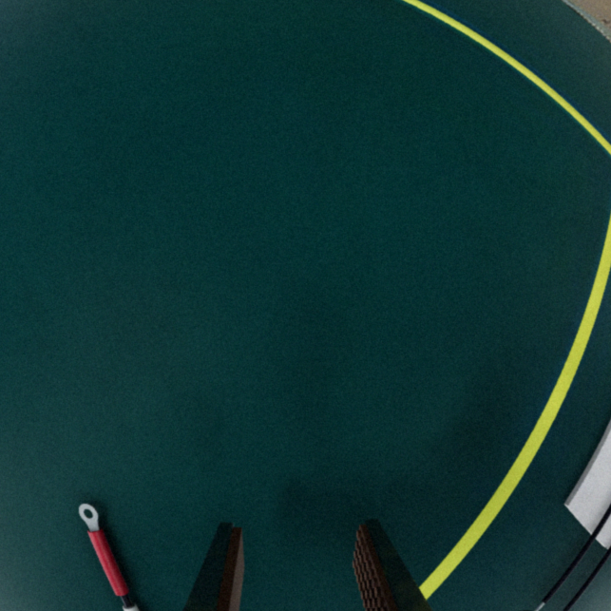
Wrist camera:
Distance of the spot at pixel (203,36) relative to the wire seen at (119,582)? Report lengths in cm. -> 30.6 cm
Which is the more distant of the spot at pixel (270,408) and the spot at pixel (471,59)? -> The spot at pixel (471,59)
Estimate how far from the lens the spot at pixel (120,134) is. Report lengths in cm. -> 15.5 cm
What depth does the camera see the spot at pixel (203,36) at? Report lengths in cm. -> 16.8 cm
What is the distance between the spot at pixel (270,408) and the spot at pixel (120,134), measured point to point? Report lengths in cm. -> 15.7 cm
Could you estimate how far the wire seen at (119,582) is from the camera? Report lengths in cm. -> 11.8 cm
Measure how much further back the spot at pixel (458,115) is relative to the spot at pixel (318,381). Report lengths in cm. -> 2.4 cm
